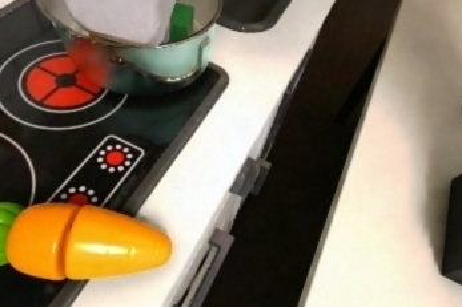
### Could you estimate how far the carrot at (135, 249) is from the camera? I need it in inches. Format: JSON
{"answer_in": 5.8}

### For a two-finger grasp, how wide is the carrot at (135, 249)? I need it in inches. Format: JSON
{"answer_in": 1.2}

